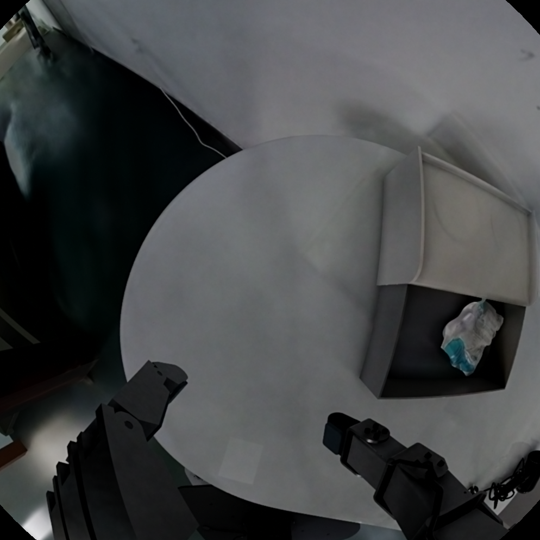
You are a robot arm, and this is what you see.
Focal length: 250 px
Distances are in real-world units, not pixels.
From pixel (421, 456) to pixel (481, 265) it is 223 mm.
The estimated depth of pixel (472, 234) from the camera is 209 mm.
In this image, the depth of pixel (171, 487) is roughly 53 mm.
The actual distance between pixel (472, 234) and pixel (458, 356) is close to 155 mm.
